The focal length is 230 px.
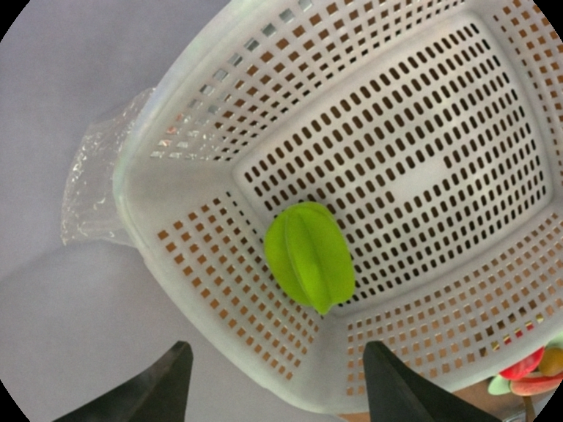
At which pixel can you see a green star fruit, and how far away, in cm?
(317,275), 15.6 cm

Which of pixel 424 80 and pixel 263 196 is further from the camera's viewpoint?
pixel 263 196

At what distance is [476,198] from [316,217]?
0.462 ft

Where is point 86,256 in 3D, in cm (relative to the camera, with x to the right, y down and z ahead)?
(-29.9, 6.9, 25.2)

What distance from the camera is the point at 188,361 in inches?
3.17

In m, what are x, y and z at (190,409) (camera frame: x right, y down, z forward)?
(-0.132, 0.286, 0.218)

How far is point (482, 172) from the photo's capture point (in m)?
0.131

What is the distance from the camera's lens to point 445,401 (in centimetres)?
3.9

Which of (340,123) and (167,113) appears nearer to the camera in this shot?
(167,113)

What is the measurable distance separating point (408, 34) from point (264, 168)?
16.9 cm

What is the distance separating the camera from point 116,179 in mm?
117

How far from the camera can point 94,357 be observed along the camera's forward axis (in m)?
0.178

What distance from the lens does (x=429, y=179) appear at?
0.495ft

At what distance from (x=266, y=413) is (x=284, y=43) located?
0.514 metres

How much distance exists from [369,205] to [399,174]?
0.039m

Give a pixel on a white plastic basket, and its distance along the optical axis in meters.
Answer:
(160, 195), 0.148 meters

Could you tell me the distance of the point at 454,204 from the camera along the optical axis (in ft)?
0.513

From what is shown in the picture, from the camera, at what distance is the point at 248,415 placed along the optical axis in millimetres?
264

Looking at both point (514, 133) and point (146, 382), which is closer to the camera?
point (146, 382)
